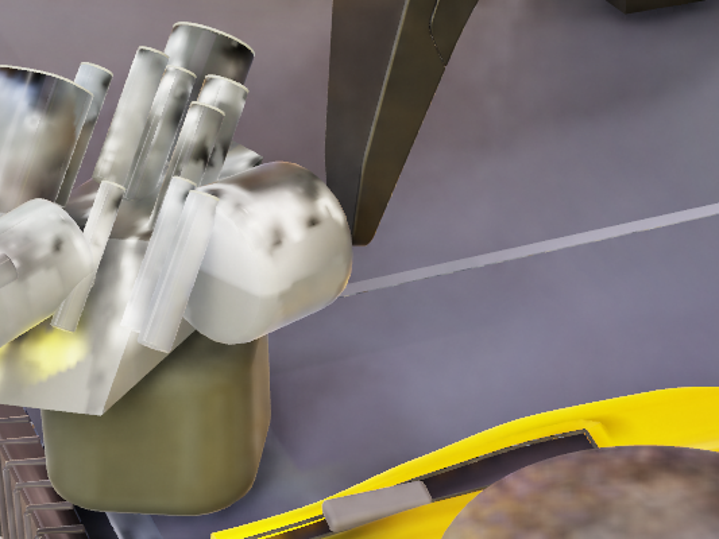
Q: What's the range from the camera to pixel 641,249?
A: 441 mm, roughly.
Q: Tell me the distance from the camera to pixel 417,88.
A: Close to 349 mm.
Q: In this picture, how far from the camera is pixel 103,214?
A: Approximately 331 mm.
Q: Is it pixel 484,130 or pixel 489,294 that's farther from the camera?
A: Probably pixel 484,130.
